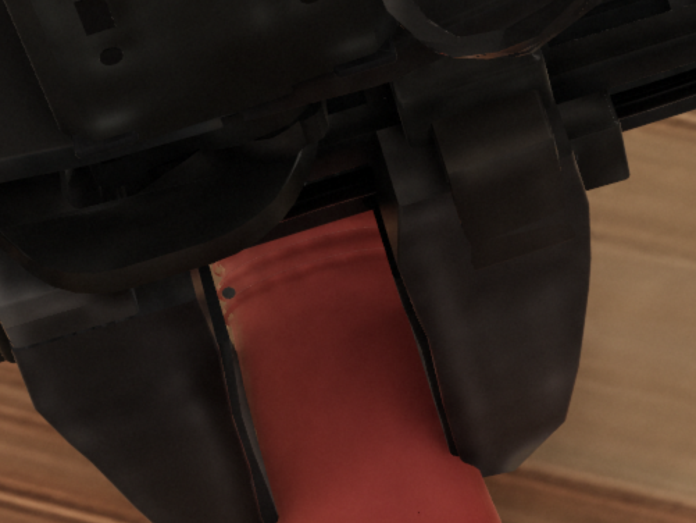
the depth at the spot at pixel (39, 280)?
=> 27.9 cm
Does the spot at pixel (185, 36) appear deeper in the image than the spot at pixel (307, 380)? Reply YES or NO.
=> NO
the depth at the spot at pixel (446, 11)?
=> 27.0 cm
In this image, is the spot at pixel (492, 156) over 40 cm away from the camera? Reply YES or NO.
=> NO
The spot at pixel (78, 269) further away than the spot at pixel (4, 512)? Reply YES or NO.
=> NO
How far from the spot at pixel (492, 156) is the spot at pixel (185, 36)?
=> 3.2 cm
